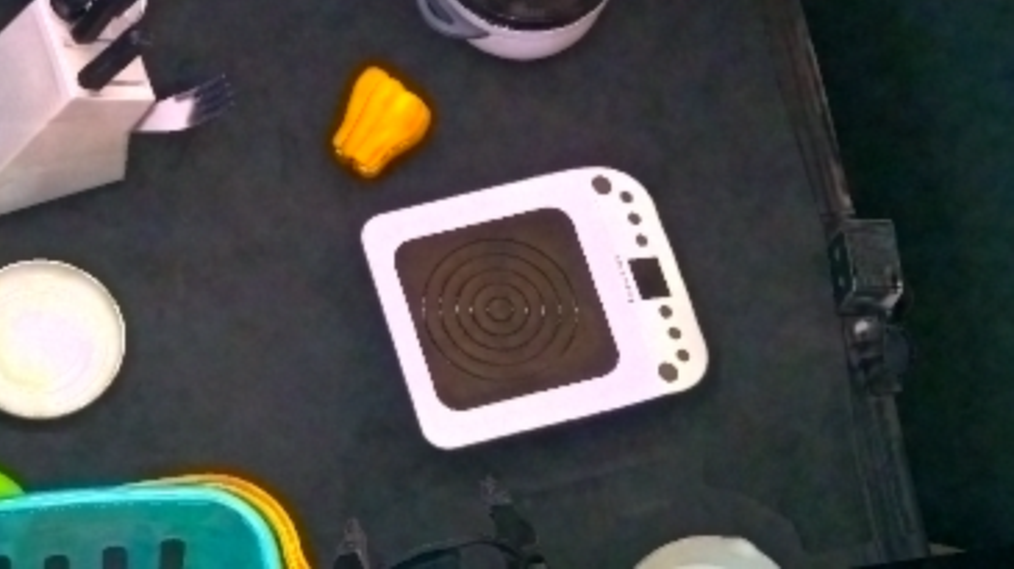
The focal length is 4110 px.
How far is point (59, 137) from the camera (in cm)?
240.4
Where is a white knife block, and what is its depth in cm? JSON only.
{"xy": [20, 134], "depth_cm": 240.1}
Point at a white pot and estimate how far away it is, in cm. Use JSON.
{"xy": [515, 40], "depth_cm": 251.0}
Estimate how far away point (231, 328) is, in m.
2.448
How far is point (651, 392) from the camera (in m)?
2.407
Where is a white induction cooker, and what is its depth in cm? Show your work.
Location: (512, 345)
Opposite edges: (392, 340), (677, 269)
Apparent size = √((677 − 392)² + (340 − 269)²) = 294 px
Physical size ≈ 18.1 cm
Depth = focal length × physical size / apparent size = 4110 × 18.1 / 294 = 253.0 cm
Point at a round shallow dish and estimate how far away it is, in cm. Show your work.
Location: (43, 328)
Opposite edges: (40, 261), (40, 418)
Apparent size = 418 − 261 = 157 px
Physical size ≈ 9.7 cm
Depth = focal length × physical size / apparent size = 4110 × 9.7 / 157 = 253.9 cm
